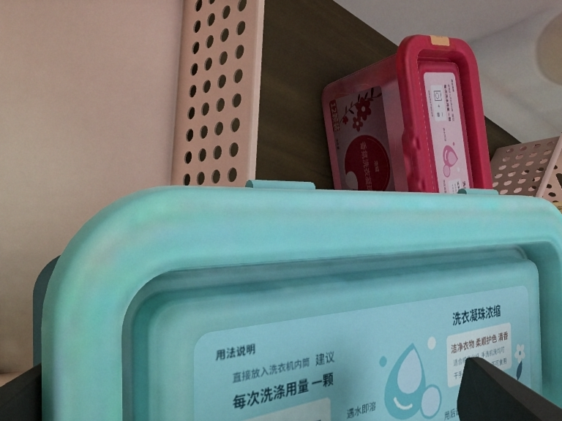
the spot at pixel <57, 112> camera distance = 295 millimeters
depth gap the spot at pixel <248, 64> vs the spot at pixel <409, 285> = 147 millimeters
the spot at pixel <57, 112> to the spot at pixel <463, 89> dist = 304 millimeters
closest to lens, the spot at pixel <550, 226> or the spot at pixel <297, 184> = the spot at pixel <297, 184>
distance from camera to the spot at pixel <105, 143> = 312 millimeters
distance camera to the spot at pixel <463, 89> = 410 millimeters
